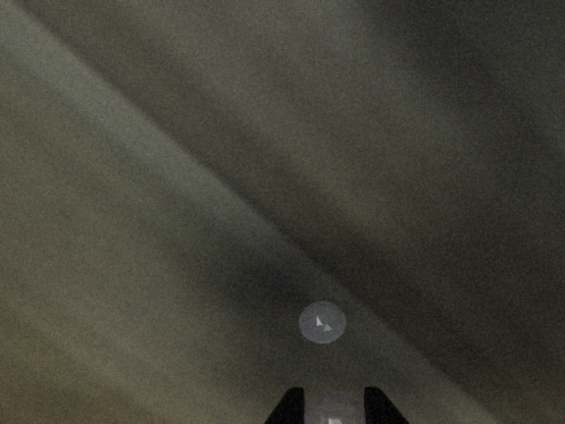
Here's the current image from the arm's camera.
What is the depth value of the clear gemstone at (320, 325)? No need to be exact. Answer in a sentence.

The clear gemstone at (320, 325) is at a depth of 13 cm.

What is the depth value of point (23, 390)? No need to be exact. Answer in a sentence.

Point (23, 390) is at a depth of 15 cm.

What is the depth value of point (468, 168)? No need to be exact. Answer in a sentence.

Point (468, 168) is at a depth of 12 cm.

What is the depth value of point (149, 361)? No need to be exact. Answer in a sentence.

Point (149, 361) is at a depth of 15 cm.

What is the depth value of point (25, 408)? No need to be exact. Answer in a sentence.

Point (25, 408) is at a depth of 16 cm.

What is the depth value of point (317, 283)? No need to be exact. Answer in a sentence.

Point (317, 283) is at a depth of 13 cm.

